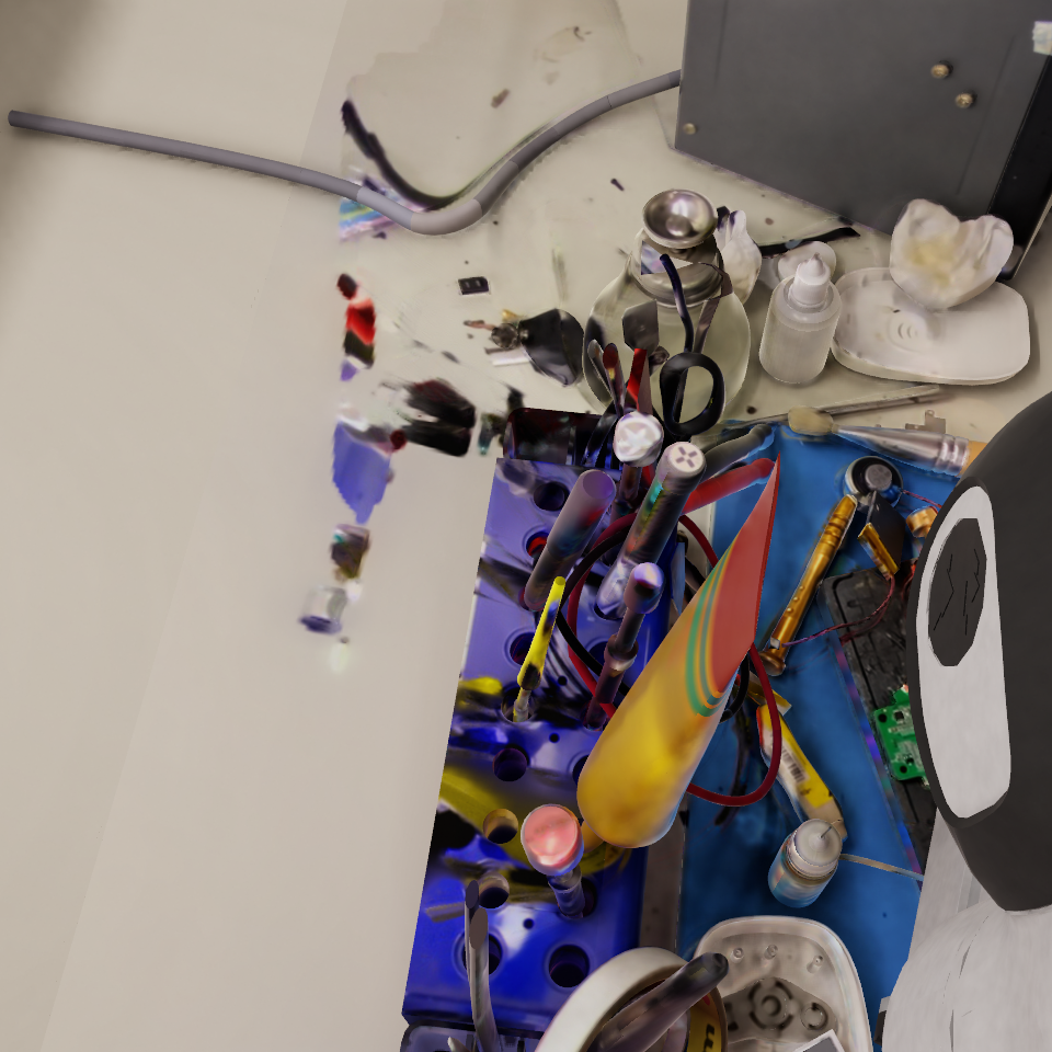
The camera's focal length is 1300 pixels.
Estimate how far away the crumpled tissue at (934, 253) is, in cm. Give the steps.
Real span ~ 5.6 cm
Edges: (890, 244), (1001, 268)
Apparent span = sqrt((1001 - 890)**2 + (268 - 244)**2) = 114 px
Distance = focal length * real span / apparent span = 1300 * 5.6 / 114 = 63.9 cm
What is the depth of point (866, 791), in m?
0.551
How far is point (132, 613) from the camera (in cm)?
59.1
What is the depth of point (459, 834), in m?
0.447
